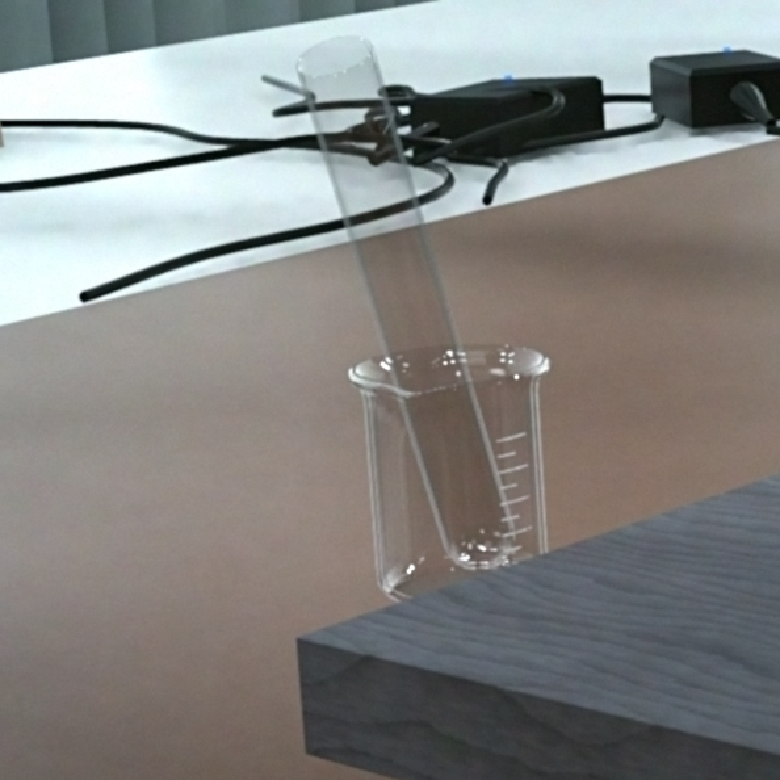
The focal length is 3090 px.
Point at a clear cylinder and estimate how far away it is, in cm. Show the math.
Pixel: (410, 267)
Endpoints: (345, 226), (419, 204)
Apparent size = √((419 − 345)² + (226 − 204)²) = 77 px
Actual size ≈ 1.8 cm
Distance = focal length × actual size / apparent size = 3090 × 1.8 / 77 = 72.2 cm
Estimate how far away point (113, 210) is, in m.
1.47
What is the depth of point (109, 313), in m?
1.19
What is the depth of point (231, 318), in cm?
116.1
